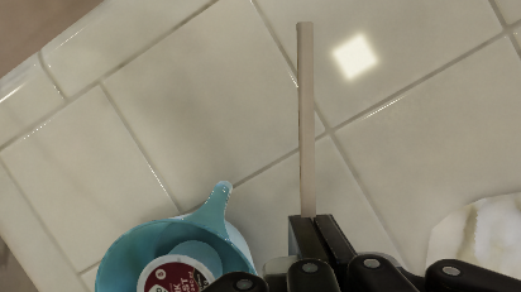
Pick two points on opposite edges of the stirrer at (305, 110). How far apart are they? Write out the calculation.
Actual size ≈ 6.5 cm
Opposite edges: (304, 21), (307, 217)
Apparent size = sqrt((307 - 304)^2 + (217 - 21)^2) = 196 px
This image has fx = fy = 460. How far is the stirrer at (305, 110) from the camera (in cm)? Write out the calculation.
Distance = focal length * actual size / apparent size = 460 * 6.5 / 196 = 15.3 cm
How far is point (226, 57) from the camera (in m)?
0.288
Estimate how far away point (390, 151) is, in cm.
28.4
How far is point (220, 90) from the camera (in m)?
0.294
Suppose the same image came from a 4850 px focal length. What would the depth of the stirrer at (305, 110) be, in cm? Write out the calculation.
Distance = focal length * actual size / apparent size = 4850 * 6.5 / 196 = 160.8 cm
